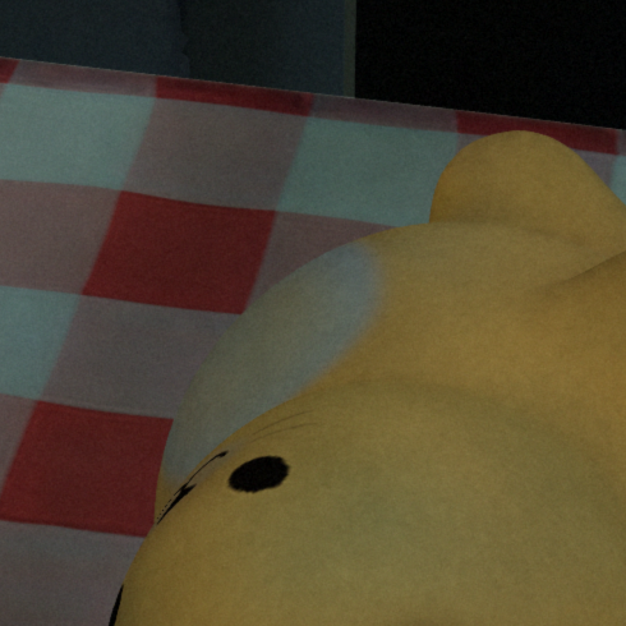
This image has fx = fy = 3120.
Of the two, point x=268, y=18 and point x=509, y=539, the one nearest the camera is point x=509, y=539.
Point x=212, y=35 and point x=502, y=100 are 11.9cm apart.
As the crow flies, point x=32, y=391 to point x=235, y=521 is 23.7cm.
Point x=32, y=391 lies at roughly 72.3cm from the camera.
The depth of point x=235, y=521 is 49.3cm.
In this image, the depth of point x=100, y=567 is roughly 67.9cm.
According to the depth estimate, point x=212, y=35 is 103.5cm from the camera.
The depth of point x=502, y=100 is 96.5cm.
